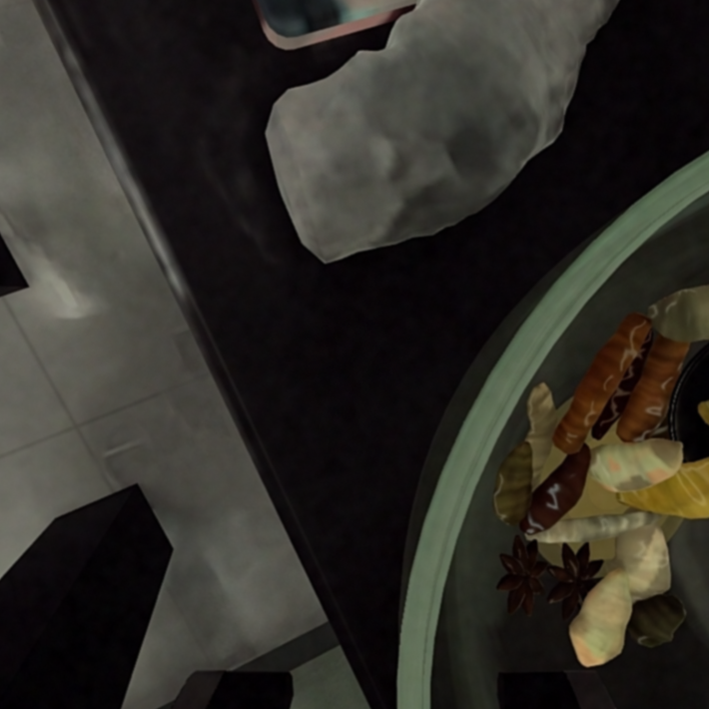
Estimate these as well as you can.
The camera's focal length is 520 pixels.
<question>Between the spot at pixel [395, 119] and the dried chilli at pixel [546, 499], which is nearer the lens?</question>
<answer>Closer: the spot at pixel [395, 119]</answer>
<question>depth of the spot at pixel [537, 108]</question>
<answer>It's about 13.4 centimeters away.</answer>
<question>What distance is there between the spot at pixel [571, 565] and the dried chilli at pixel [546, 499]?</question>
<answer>Around 2.9 centimeters, point to point.</answer>
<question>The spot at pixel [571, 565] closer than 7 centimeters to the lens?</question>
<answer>no</answer>
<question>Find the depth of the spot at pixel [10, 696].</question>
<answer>Maybe 45.4 centimeters.</answer>
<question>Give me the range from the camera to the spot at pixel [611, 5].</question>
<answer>14.5 centimeters.</answer>
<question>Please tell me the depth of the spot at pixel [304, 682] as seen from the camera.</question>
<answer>Depth: 89.2 centimeters.</answer>
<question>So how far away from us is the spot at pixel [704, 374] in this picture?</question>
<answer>I'd estimate 16.9 centimeters.</answer>
